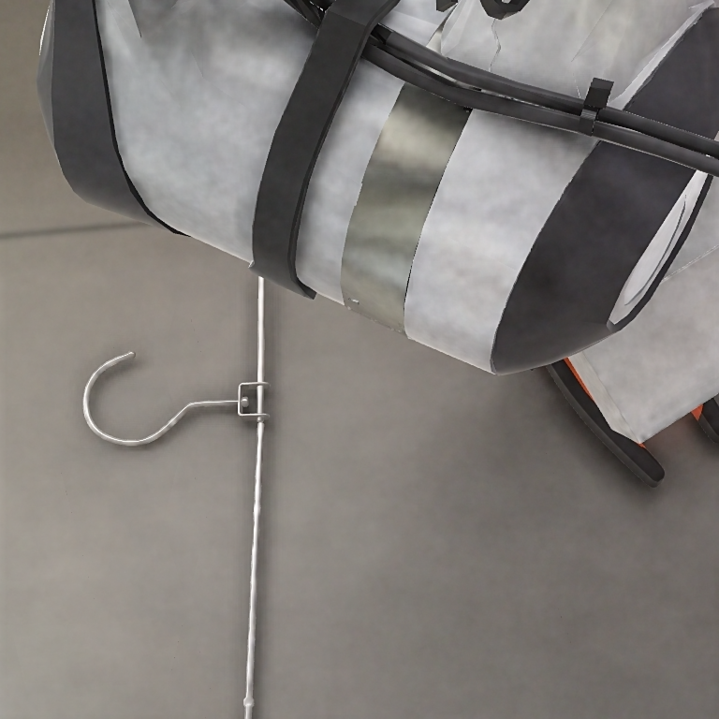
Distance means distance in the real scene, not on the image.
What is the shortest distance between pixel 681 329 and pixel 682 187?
123 millimetres

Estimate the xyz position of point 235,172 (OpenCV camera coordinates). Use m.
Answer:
(-0.032, -0.048, 0.452)

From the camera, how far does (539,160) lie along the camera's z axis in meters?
0.426

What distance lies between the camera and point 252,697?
0.710 metres

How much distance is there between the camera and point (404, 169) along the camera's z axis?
1.422 ft

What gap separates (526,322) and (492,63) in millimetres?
65

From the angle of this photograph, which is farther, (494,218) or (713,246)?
(713,246)

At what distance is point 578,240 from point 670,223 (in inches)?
1.84

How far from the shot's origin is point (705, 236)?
0.569 meters

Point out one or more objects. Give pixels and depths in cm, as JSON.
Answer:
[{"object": "curved hook", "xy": [254, 386], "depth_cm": 75.8}]

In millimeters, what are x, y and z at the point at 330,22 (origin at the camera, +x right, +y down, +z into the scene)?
(-7, -83, 433)

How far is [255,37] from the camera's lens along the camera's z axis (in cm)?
44.4

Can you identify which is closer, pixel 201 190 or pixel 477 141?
pixel 477 141

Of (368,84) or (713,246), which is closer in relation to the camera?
(368,84)

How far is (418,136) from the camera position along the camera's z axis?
0.432 meters

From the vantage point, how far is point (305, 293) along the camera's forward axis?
1.569 feet

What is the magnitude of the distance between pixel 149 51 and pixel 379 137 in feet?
0.209

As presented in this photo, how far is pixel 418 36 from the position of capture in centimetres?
44.0
